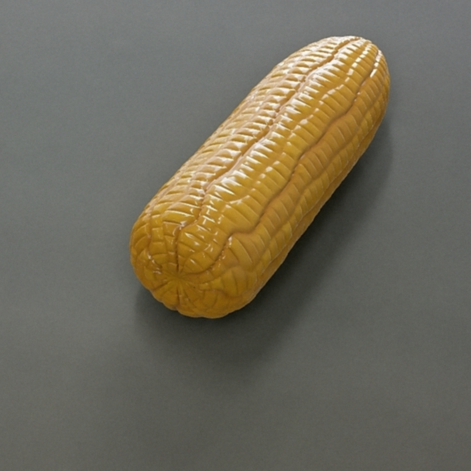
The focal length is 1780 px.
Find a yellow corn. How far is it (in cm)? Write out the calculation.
Pixel: (312, 135)
Endpoints: (214, 131), (317, 213)
Span in pixels = sqrt((317 - 214)^2 + (213 - 131)^2) = 132 px
Physical span ≈ 4.3 cm
Depth = focal length * physical span / span in pixels = 1780 * 4.3 / 132 = 58.0 cm
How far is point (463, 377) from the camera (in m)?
0.570
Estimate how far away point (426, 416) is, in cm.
55.7
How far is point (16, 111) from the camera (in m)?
0.624
